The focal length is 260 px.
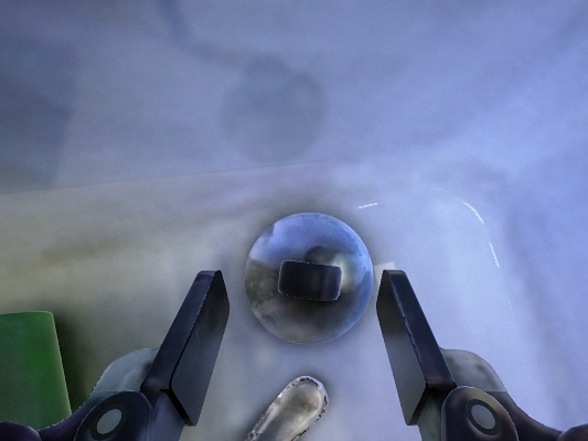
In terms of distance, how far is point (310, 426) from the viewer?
6.07 inches

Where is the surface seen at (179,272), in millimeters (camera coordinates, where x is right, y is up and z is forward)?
(-74, -34, 176)

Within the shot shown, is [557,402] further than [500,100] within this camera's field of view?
Yes

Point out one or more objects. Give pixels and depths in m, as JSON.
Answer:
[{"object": "metal kettle lid", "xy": [292, 270], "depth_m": 0.123}]

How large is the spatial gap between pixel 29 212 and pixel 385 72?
174mm

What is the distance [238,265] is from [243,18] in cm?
13.7

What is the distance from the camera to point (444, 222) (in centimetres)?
16.6

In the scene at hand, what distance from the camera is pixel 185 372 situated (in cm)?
6.5

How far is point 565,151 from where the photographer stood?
121mm

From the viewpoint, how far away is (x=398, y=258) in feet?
0.544

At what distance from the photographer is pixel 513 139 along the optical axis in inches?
5.22

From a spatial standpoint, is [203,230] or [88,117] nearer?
[88,117]

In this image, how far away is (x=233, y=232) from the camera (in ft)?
0.578

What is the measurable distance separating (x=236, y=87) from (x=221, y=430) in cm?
18.7

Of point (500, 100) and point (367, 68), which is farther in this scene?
point (500, 100)

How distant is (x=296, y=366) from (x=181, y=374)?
11.6 cm

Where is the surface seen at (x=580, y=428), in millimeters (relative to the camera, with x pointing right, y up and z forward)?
(53, -38, 46)

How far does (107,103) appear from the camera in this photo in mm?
81
